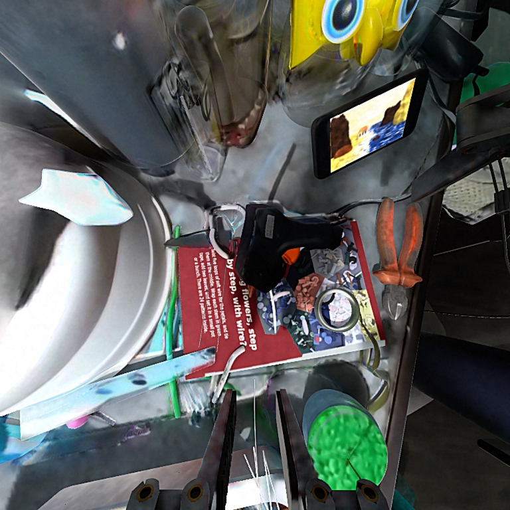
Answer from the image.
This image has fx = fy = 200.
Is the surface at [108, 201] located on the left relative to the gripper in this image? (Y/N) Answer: Y
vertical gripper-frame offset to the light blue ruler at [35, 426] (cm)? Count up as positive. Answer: -7.0
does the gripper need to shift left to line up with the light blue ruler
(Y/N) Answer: Y
